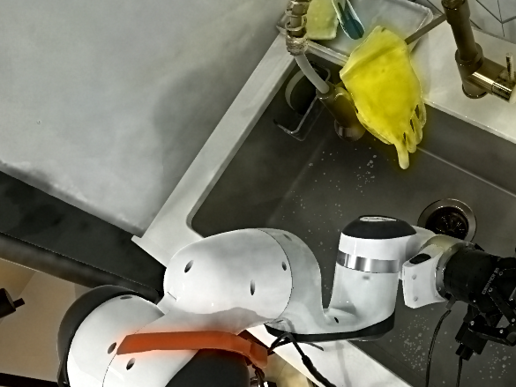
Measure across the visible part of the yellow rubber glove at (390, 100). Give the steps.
True size ≈ 18.8 cm
Endpoints: (364, 39), (413, 152)
Apparent size = √((413 − 364)² + (152 − 39)²) = 123 px
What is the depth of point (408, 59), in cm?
84.0
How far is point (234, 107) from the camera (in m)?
1.182
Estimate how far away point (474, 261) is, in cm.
80.6
